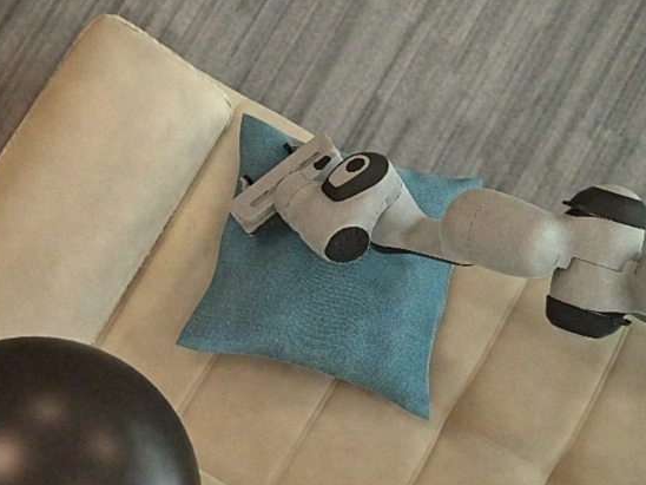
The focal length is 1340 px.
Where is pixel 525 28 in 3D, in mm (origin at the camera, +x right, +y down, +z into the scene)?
(424, -447, 2796)

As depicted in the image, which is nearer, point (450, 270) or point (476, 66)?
point (450, 270)

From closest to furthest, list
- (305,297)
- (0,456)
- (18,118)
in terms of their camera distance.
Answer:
(0,456) < (305,297) < (18,118)

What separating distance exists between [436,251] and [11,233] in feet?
2.28

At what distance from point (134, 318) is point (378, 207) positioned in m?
0.52

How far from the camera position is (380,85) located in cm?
277.5

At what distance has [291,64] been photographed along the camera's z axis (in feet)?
9.12

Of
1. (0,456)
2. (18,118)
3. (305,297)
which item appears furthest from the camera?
(18,118)

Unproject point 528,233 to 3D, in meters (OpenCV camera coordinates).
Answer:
(0.279, -0.013, 1.810)

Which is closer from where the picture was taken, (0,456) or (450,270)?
(0,456)

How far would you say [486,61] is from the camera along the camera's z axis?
9.134 feet

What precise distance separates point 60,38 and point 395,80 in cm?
70.1

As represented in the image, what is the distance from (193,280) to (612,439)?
30.11 inches

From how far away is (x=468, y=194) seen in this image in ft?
6.23

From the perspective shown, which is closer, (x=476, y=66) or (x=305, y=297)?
(x=305, y=297)

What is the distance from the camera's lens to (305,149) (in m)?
2.19

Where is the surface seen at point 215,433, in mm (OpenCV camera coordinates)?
(-184, 325, 2281)

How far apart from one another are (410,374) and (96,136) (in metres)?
0.65

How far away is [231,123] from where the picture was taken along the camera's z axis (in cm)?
236.4

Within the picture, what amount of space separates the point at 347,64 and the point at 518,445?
92.2 cm

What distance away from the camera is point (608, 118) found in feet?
9.08

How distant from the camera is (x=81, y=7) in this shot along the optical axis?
2.79 m

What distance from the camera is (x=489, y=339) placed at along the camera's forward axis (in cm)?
229.7
